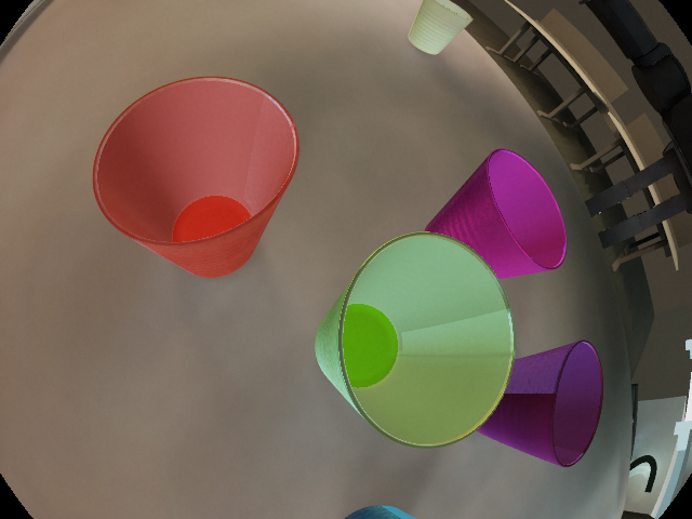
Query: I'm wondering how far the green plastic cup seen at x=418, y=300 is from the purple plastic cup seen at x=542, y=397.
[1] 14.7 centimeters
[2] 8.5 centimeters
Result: 2
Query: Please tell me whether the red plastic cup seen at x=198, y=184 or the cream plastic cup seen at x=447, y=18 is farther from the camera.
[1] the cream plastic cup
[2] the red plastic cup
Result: 1
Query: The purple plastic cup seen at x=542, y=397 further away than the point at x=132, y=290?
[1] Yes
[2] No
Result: 2
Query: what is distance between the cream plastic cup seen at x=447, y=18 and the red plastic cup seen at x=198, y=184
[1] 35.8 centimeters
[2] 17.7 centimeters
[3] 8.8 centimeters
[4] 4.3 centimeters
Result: 1
